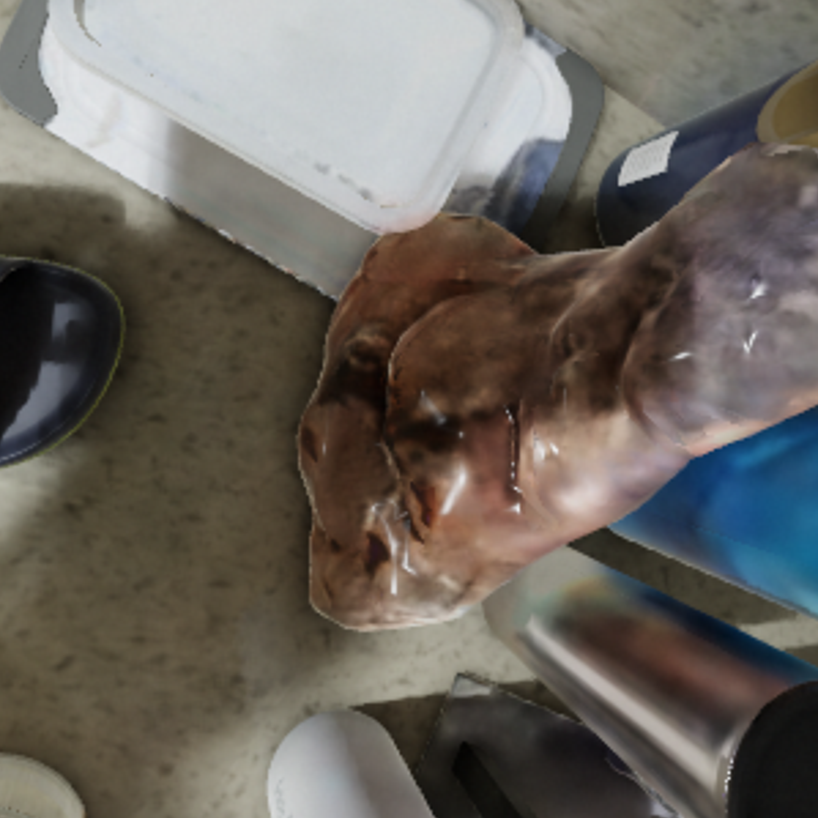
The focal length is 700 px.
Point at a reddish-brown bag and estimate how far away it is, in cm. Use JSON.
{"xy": [570, 387], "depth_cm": 30.2}
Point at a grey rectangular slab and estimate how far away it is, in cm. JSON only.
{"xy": [329, 261], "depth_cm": 38.4}
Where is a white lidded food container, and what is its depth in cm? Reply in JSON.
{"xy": [261, 6], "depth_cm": 38.1}
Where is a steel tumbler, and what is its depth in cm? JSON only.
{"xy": [584, 636], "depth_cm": 30.5}
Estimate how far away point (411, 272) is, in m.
0.369
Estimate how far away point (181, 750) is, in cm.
36.4
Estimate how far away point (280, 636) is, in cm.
37.8
